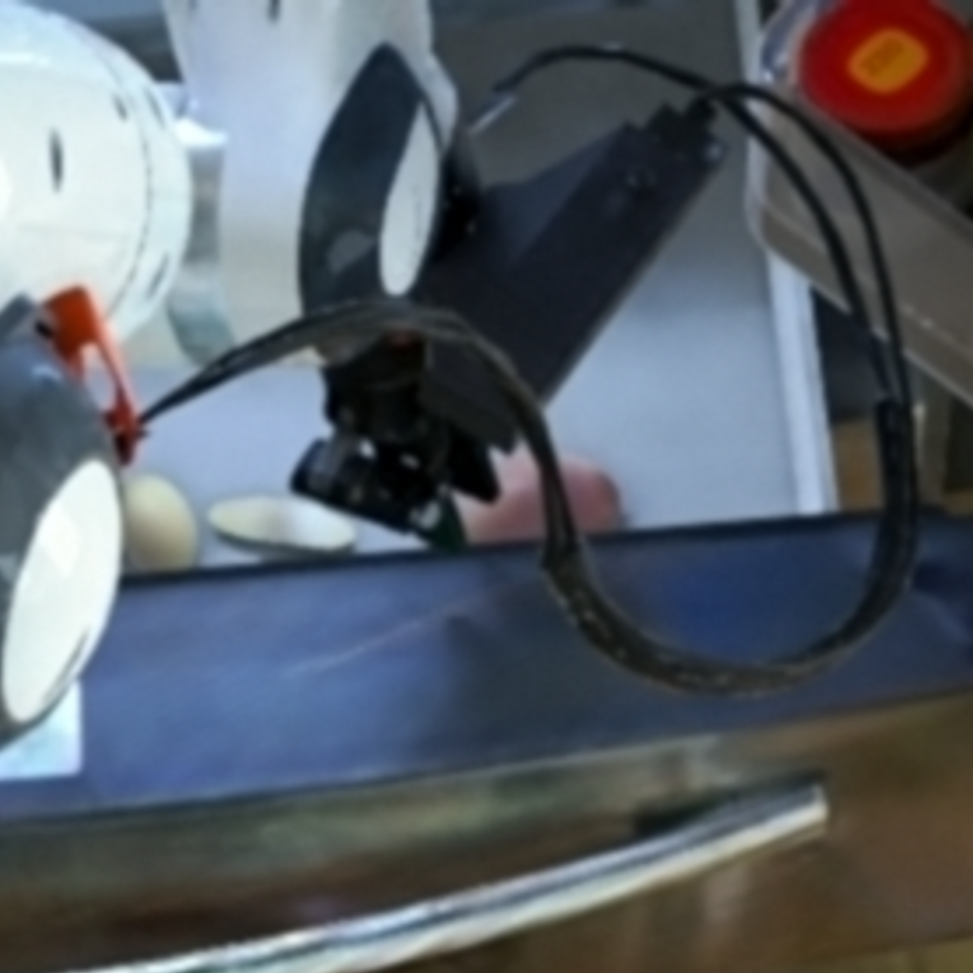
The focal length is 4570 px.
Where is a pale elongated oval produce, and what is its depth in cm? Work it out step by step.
Location: (302, 519)
Endpoints: (210, 512), (353, 530)
Apparent size = √((353 − 210)² + (530 − 512)²) = 144 px
Real size ≈ 6.5 cm
Distance from the camera = focal length × real size ÷ apparent size = 4570 × 6.5 ÷ 144 = 206.3 cm
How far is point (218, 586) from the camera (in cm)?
183.1
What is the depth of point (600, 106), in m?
2.136
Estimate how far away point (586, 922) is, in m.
1.903
